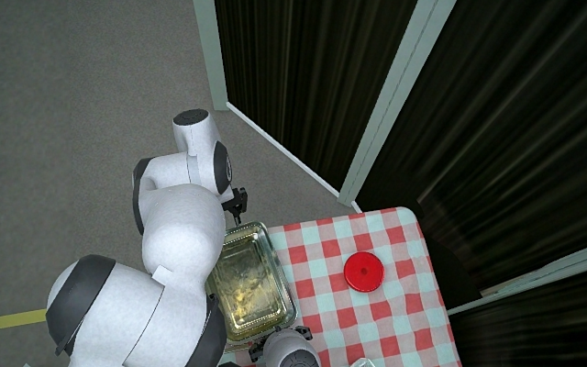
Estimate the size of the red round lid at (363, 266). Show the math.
Actual size: about 9.8 cm
Opposite edges: (363, 251), (363, 292)
Size in the image = 292 - 251 = 41 px
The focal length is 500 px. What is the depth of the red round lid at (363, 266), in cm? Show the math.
Distance = focal length * actual size / size in the image = 500 * 9.8 / 41 = 119.5 cm
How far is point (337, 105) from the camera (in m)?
1.463
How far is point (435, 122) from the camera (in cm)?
116.3
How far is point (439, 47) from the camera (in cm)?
101.3
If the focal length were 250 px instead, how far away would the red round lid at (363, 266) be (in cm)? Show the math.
Distance = focal length * actual size / size in the image = 250 * 9.8 / 41 = 59.8 cm
